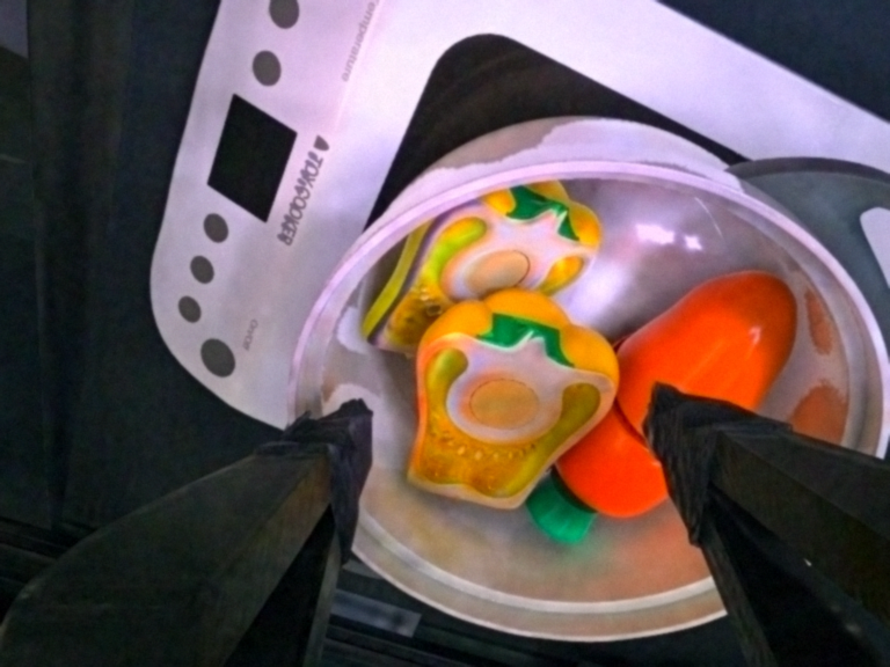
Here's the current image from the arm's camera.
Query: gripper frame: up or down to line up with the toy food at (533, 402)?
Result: Down.
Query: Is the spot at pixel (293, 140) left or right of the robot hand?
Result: Left.
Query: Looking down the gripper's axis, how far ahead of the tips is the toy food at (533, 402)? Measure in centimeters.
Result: Roughly 1.9 centimeters.
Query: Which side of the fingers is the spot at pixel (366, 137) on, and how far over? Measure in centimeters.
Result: 3.1 centimeters to the left.
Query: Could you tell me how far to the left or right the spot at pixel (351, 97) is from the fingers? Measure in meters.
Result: 0.034 meters to the left.
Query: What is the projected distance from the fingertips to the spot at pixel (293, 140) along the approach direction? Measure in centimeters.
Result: Roughly 6.7 centimeters.
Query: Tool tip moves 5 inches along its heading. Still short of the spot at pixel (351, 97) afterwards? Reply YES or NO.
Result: NO.
